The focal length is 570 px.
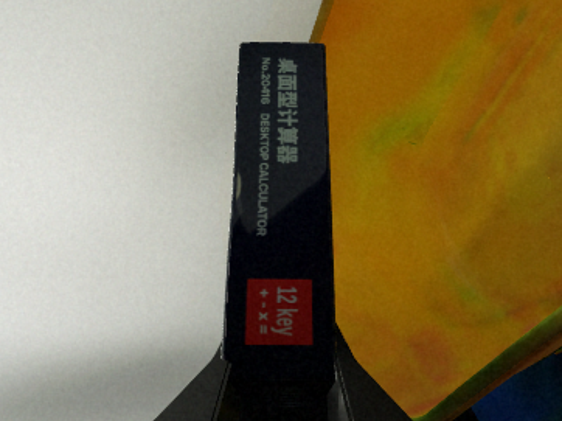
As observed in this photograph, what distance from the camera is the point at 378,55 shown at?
36.2 centimetres

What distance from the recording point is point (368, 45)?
1.154ft

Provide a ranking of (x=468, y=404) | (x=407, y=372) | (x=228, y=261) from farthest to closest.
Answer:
(x=407, y=372) → (x=468, y=404) → (x=228, y=261)

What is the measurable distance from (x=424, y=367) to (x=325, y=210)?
0.735 feet

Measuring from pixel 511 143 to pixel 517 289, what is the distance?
10.6cm

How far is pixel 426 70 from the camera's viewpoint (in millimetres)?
394

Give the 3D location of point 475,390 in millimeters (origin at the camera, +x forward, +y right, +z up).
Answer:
(266, 91, -83)

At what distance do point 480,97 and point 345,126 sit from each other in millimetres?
98

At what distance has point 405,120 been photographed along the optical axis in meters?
0.434

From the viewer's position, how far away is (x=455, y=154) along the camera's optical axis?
437 mm

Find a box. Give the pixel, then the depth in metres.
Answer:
(295, 196), 0.204 metres

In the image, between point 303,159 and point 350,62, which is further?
point 350,62

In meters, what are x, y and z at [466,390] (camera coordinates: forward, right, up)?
(0.271, 0.088, -0.085)

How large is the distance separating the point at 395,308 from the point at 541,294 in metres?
0.101

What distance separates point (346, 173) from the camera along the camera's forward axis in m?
0.443

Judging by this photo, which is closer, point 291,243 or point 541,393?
point 291,243

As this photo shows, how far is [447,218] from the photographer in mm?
459

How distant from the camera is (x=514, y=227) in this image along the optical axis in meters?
0.401
